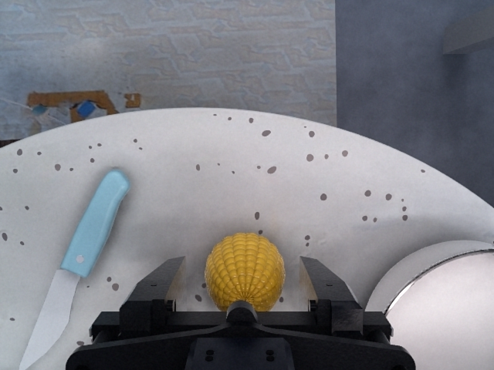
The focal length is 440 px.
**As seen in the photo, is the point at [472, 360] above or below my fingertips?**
below

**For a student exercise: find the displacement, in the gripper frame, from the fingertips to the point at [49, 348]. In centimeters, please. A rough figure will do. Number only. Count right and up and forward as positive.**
[-9, -4, 1]

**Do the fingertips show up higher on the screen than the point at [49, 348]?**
yes

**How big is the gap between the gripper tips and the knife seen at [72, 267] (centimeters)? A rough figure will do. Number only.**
8

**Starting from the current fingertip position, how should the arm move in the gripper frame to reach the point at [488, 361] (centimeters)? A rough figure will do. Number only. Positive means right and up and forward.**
[12, -5, 1]

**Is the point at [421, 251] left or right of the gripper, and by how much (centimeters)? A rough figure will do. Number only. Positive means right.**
8

